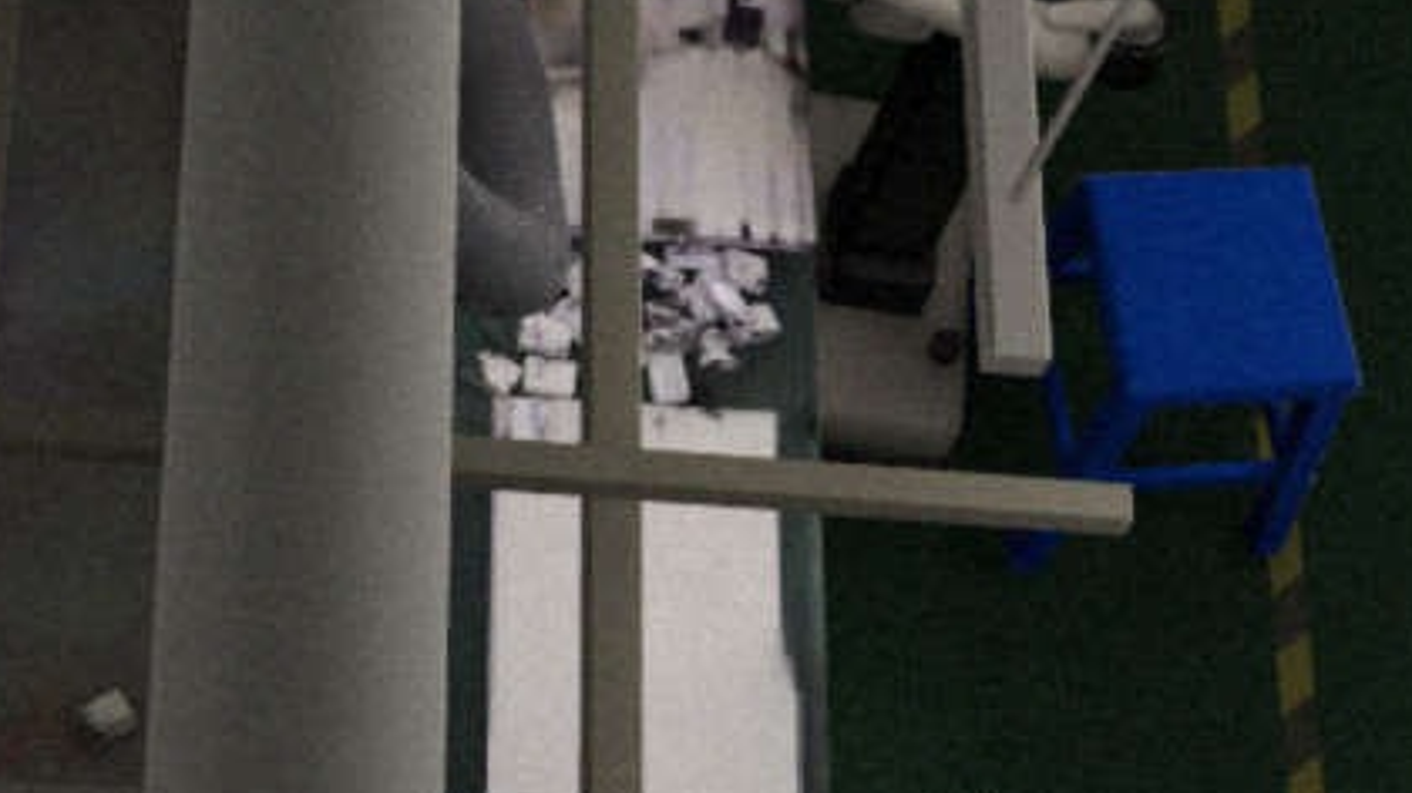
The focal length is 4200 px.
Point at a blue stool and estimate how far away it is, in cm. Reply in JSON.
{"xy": [1238, 327], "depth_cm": 501.2}
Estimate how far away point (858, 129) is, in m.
5.32
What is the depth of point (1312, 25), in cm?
582.4
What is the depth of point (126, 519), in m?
4.22
